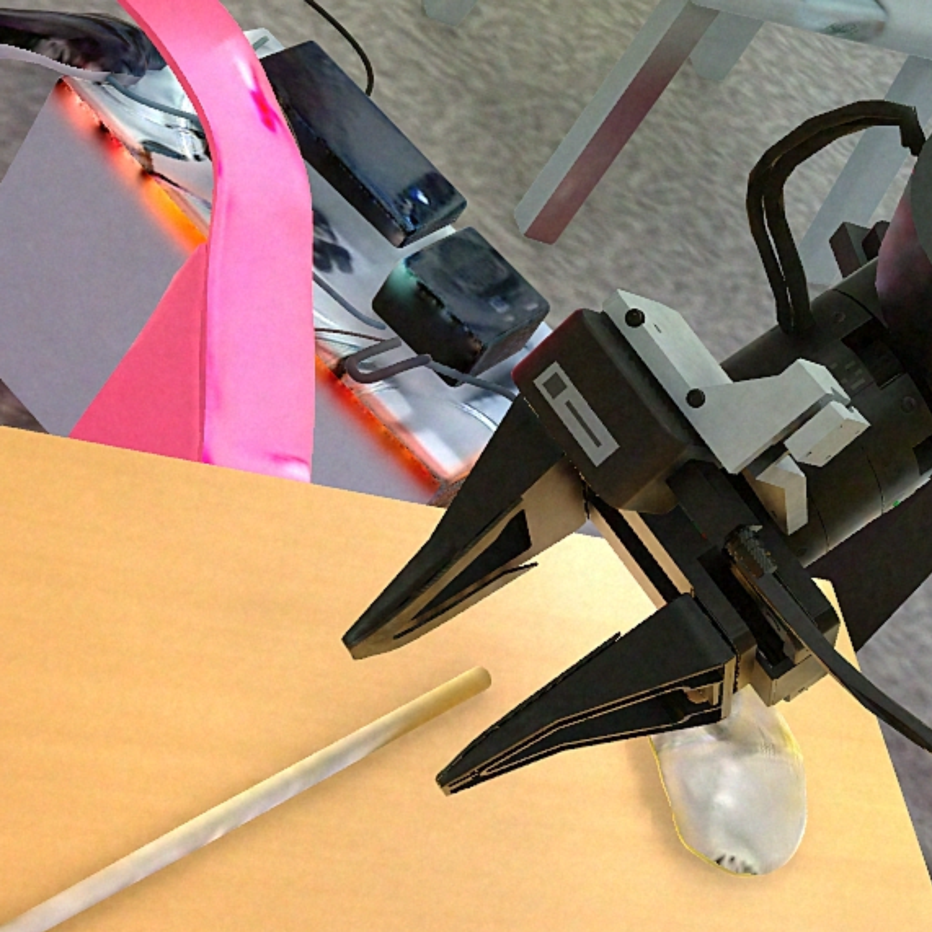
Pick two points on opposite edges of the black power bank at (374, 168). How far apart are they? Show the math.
Real span: about 14.4 cm
Edge pixels: (267, 55), (434, 231)
Span in the image = sqrt((434 - 267)^2 + (231 - 55)^2) = 243 px
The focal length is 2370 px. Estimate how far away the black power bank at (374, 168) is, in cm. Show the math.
Distance from the camera = focal length * real span / span in the image = 2370 * 14.4 / 243 = 140.4 cm
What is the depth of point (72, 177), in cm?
133.8
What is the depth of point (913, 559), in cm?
110.5
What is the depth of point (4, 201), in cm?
137.2
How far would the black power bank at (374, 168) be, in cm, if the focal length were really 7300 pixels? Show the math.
Distance from the camera = focal length * real span / span in the image = 7300 * 14.4 / 243 = 432.6 cm
